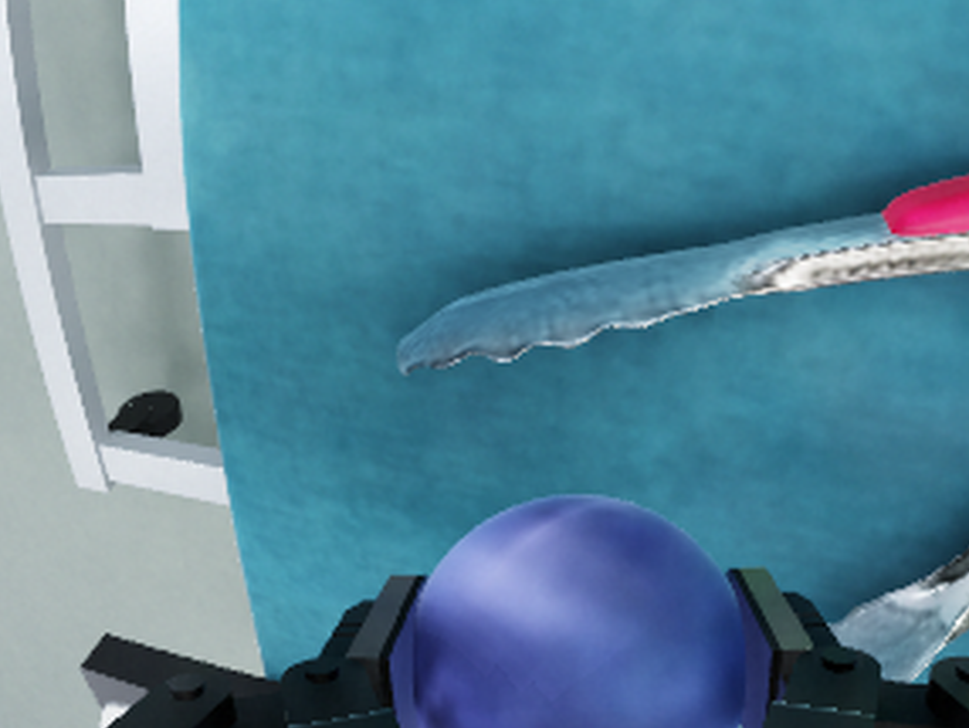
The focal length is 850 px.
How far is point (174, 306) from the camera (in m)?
1.083
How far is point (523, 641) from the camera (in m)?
0.121
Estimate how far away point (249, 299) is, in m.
0.200
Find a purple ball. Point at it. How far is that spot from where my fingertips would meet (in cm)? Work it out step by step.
Where the fingertips would meet: pixel (578, 626), depth ≈ 15.3 cm
Purple ball: pixel (526, 695), depth ≈ 11.9 cm
Forward = object depth - fingertip depth = 11.9 - 15.3 = -3.4 cm
Right of the fingertips ≈ -0.8 cm
Down from the fingertips ≈ 0.5 cm
Straight-line distance = sqrt(forward^2 + right^2 + down^2) = sqrt((-3.4)^2 + (-0.8)^2 + 0.5^2) = 3.5 cm
